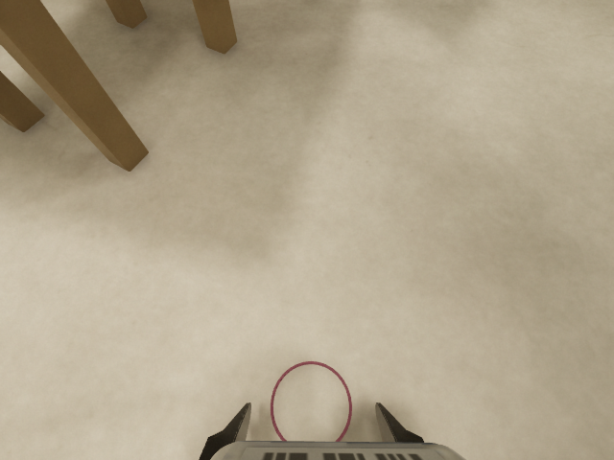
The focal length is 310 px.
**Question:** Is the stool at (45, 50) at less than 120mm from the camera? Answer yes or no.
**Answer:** No.

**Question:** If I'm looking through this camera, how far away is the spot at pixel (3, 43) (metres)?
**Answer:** ~0.161m.

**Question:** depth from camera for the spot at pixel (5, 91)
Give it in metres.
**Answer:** ~0.244m.

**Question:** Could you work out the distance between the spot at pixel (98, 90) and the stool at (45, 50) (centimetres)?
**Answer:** ~3.5cm.

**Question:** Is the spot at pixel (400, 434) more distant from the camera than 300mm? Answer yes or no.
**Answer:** No.

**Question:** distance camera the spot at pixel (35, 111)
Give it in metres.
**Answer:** ~0.269m.

